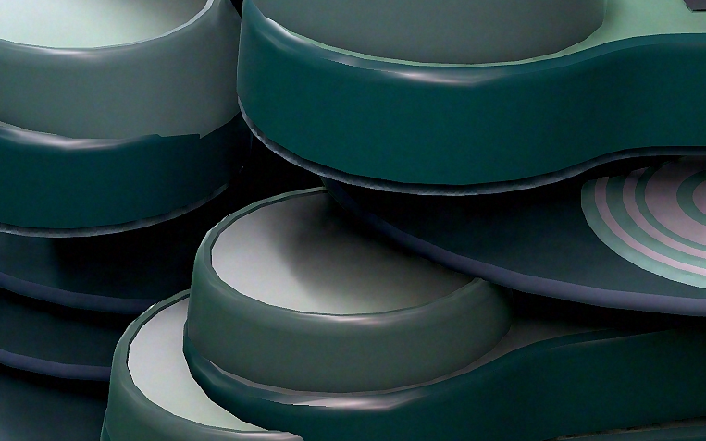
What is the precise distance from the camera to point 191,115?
0.613 meters

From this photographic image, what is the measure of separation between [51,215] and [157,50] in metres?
0.048

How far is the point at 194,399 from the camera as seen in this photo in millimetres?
606

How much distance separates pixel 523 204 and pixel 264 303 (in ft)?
0.239

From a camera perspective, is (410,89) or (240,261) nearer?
(410,89)

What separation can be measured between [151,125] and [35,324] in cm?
12.0

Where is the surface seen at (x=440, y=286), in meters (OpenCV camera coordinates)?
(0.021, 0.016, 0.598)

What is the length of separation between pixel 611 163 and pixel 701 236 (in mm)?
35

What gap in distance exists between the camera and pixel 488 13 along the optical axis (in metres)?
0.535

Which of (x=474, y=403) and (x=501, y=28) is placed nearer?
(x=501, y=28)

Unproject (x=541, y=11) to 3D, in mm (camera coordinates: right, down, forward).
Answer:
(40, -45, 541)

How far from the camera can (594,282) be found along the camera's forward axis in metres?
0.592

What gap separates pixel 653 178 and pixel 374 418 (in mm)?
97

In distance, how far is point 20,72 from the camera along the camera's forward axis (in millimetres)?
598

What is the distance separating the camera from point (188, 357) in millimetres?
619

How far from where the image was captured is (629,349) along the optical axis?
2.013ft

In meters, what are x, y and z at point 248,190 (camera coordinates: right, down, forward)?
(-0.030, -0.009, 0.731)

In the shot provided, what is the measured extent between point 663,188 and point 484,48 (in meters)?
0.102

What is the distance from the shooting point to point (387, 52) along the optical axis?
0.541 metres

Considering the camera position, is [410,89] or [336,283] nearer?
[410,89]

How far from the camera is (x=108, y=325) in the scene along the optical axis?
0.707 metres
